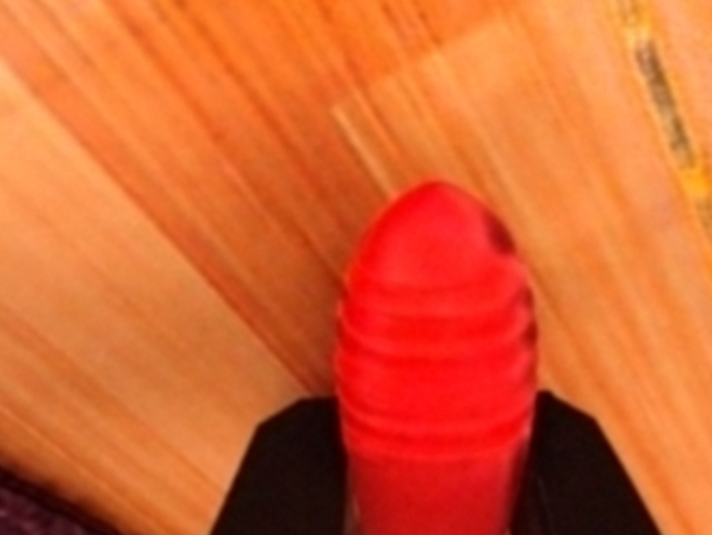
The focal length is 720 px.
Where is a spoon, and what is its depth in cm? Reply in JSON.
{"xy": [467, 385], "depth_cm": 7.7}
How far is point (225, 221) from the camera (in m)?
0.10
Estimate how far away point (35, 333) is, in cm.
11.3
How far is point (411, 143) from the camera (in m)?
0.09
